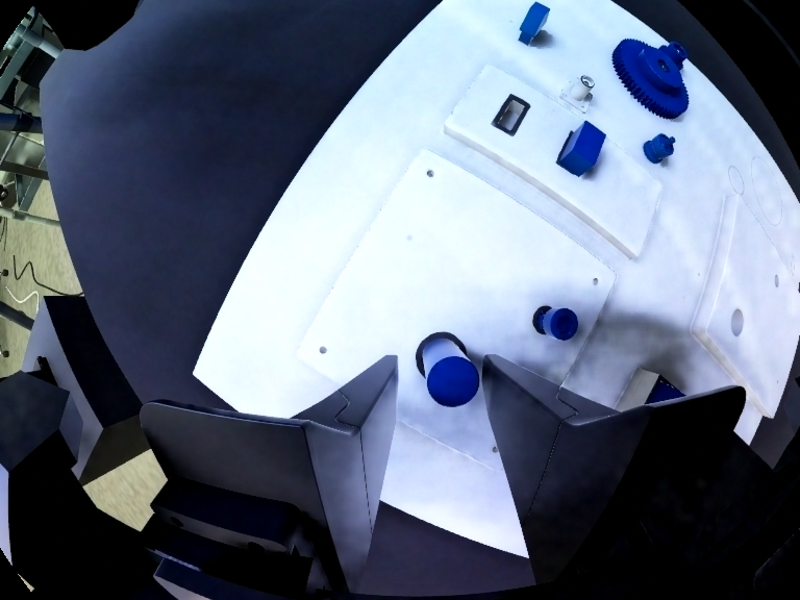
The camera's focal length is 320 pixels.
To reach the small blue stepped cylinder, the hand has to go right.
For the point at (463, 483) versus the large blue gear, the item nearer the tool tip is the point at (463, 483).
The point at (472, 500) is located 9.0 cm from the end effector's fingertips.
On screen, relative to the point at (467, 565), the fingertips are higher.
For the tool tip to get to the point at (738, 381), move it 22.0 cm right, 3.8 cm down and 2.1 cm forward.
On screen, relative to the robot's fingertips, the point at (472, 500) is lower.
